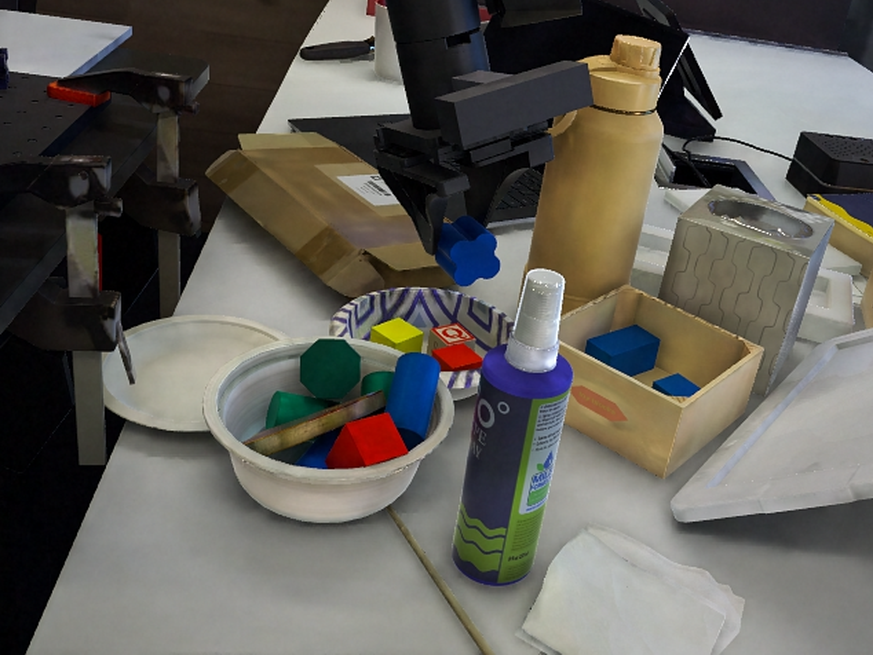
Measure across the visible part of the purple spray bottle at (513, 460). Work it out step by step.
Real size: about 4.8 cm
Opposite edges: (468, 452), (553, 467)
Apparent size = sqrt((553 - 468)^2 + (467 - 452)^2) = 86 px
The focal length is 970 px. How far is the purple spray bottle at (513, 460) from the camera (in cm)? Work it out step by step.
Depth = focal length * real size / apparent size = 970 * 4.8 / 86 = 54.1 cm
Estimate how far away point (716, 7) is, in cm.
224.2
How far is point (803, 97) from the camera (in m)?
1.844
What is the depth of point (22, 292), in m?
0.514
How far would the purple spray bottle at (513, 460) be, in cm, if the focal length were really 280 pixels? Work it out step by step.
Depth = focal length * real size / apparent size = 280 * 4.8 / 86 = 15.6 cm
